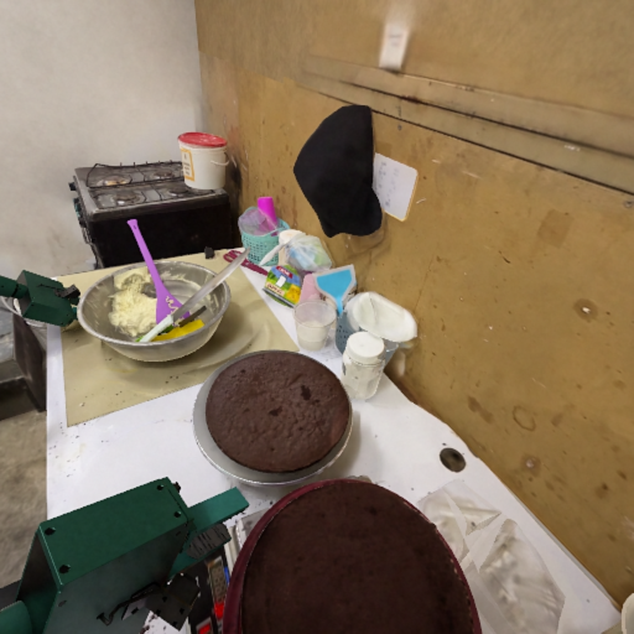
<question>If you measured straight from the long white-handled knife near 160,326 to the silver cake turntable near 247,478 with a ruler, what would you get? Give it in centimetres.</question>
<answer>50.5cm</answer>
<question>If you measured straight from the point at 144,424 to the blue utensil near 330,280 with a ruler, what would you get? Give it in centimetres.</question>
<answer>55.8cm</answer>
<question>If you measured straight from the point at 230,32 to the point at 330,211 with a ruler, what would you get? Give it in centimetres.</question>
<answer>96.5cm</answer>
